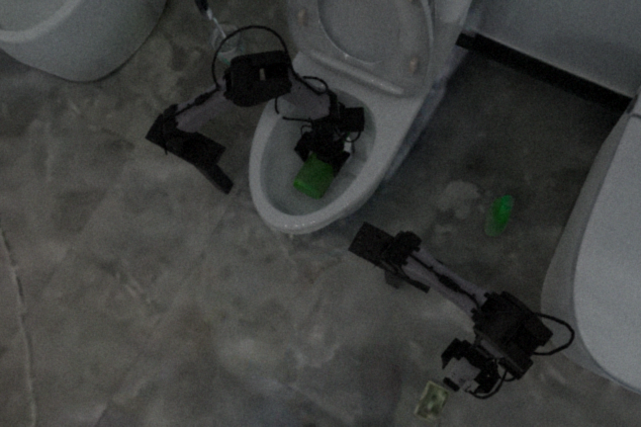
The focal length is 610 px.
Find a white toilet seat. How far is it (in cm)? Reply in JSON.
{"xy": [412, 76], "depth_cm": 145.0}
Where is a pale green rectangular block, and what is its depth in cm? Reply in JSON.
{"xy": [429, 413], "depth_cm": 169.7}
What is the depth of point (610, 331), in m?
1.25
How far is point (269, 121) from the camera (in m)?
1.59
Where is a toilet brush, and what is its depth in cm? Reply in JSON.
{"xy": [204, 10], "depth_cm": 183.4}
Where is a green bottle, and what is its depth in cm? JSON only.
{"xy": [497, 225], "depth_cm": 170.0}
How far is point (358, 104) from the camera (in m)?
1.60
